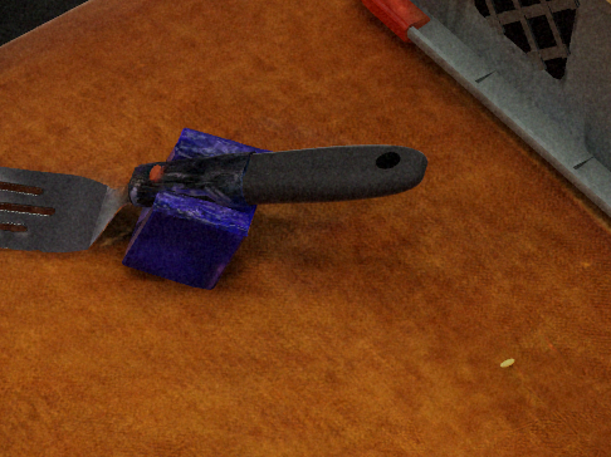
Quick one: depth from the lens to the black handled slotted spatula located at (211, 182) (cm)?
145 cm
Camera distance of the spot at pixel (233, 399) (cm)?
143 cm
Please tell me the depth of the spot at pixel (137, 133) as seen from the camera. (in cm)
154 cm
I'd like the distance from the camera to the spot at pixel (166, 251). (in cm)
146 cm
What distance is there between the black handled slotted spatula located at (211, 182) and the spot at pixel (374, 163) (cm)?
6 cm
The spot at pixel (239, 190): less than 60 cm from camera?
no
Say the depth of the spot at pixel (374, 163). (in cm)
143 cm
